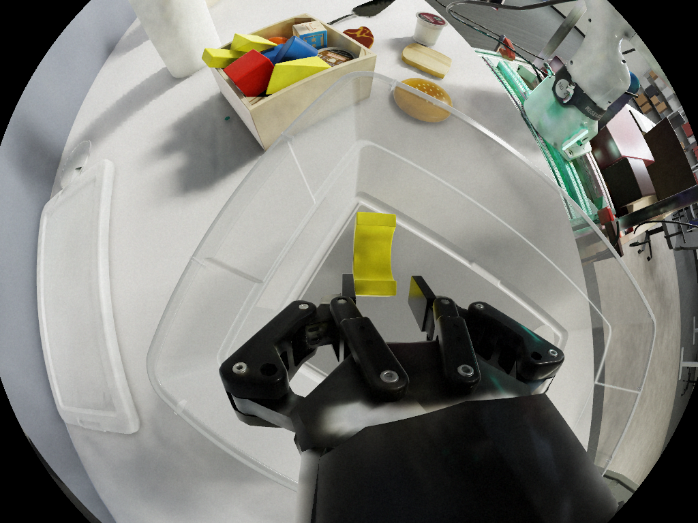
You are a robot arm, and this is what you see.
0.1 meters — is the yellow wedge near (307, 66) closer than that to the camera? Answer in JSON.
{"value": false}

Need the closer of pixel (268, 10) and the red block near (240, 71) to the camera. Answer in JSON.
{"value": "red block near (240, 71)"}

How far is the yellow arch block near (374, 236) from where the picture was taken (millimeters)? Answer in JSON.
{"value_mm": 194}

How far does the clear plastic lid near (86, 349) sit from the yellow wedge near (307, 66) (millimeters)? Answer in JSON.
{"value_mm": 370}

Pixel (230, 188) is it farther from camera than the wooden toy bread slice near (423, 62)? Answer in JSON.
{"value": false}

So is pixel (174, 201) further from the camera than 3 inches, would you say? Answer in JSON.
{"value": true}

